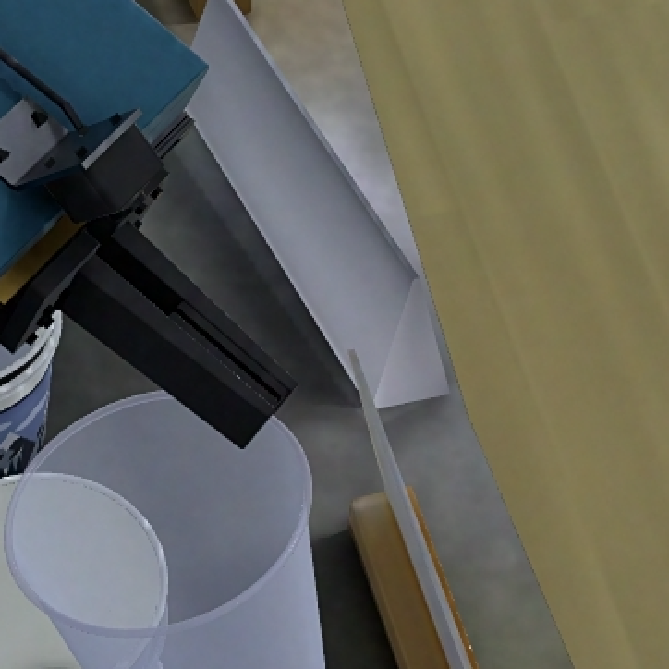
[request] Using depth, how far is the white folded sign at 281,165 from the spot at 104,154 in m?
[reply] Approx. 0.58m
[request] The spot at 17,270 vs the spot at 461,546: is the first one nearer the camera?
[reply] Yes
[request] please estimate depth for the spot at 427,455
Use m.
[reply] Approx. 1.25m
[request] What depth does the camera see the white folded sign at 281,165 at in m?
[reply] Approx. 1.30m
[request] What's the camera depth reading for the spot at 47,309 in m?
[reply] Approx. 0.75m
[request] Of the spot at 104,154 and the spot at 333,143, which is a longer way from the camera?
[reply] The spot at 333,143
